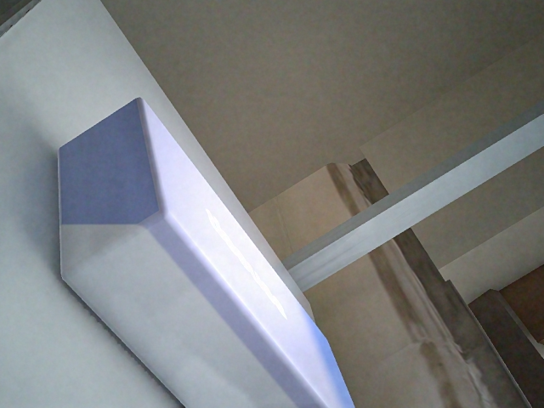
Input: Along the viewing direction, how far away is the surface at (216,345)?
Options: 15.2 inches | 27.7 inches
Output: 15.2 inches
Input: the depth at the surface at (197,172)?
Options: 3.3 inches | 10.2 inches | 18.0 inches | 5.8 inches
Output: 18.0 inches
Input: what is distance of the surface at (150,202) to the camera
Options: 14.1 inches | 29.7 inches
Output: 14.1 inches
Input: From the viewpoint of this shot, is the surface at (99,252) under 7 inches away?
Options: No | Yes
Output: No
Input: Seen from the camera, which is farther off, the surface at (174,153) or the surface at (495,317)?
Options: the surface at (495,317) | the surface at (174,153)
Output: the surface at (495,317)
Input: What's the depth of the surface at (84,167) in this frame?
Options: 16.2 inches | 5.9 inches | 9.7 inches
Output: 16.2 inches
